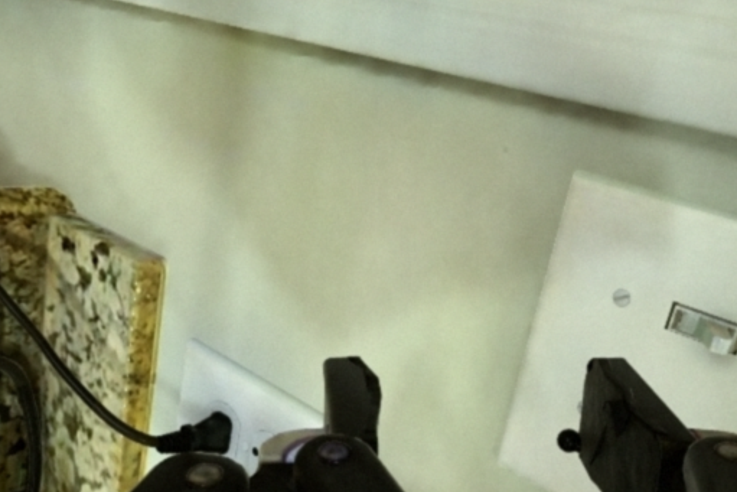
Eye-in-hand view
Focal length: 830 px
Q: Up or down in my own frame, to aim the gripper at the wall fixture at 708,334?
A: down
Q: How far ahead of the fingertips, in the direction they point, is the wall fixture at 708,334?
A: about 4.0 inches
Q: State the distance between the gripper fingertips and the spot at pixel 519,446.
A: about 7.2 inches
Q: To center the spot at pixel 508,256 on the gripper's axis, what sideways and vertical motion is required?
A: right 1.9 inches, down 0.7 inches
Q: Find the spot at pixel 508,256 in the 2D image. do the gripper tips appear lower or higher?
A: lower
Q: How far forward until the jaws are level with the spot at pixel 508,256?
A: about 6.8 inches
